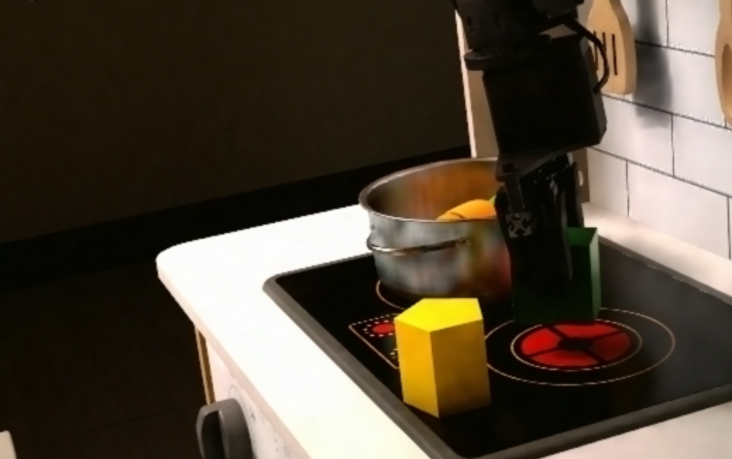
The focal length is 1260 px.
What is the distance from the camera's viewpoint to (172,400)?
196.0 cm

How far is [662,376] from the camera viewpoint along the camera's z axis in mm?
555

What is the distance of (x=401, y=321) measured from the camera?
0.544 m

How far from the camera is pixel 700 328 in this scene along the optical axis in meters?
0.600

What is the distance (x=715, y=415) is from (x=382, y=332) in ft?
0.593

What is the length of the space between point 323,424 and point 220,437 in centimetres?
15.7

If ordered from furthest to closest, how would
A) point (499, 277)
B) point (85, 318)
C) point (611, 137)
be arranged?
point (85, 318) → point (611, 137) → point (499, 277)

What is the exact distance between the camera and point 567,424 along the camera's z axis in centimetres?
52.2

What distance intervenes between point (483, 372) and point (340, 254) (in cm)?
24.9

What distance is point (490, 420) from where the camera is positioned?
53.4 cm

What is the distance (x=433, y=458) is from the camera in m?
0.512

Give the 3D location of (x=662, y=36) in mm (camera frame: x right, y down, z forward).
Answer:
(166, -108, 705)

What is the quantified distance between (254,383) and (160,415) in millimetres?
1346

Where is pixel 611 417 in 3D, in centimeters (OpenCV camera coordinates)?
(10.1, 7.7, 52.4)

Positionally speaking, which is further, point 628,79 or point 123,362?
point 123,362

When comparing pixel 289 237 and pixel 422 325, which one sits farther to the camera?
pixel 289 237

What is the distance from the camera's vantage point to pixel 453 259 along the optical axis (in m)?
0.639
